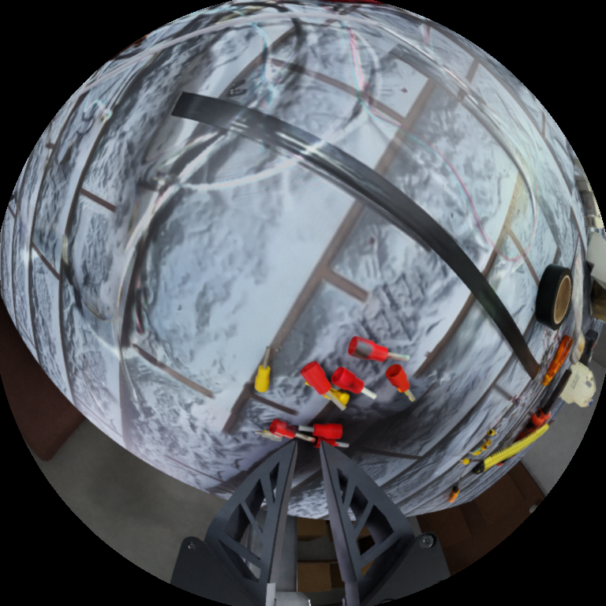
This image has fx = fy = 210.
Give me the range from the camera to the black insulating tape roll at (x=544, y=309).
=> 9.5 centimetres
I'd like the distance from the camera to the yellow ferrule at (x=263, y=375).
=> 10.7 centimetres
Tell me the distance between the yellow ferrule at (x=263, y=375) and the red ferrule at (x=360, y=349).
=> 5.2 centimetres
How far away from the viewer does the point at (x=278, y=263) sit?
=> 9.7 centimetres
What's the camera's distance to the point at (x=454, y=179)?
=> 8.3 centimetres
Where along the depth axis is the red ferrule at (x=360, y=349), counting from the camera?
=> 9.8 centimetres
please estimate depth for the point at (x=100, y=375)
=> 11.9 centimetres
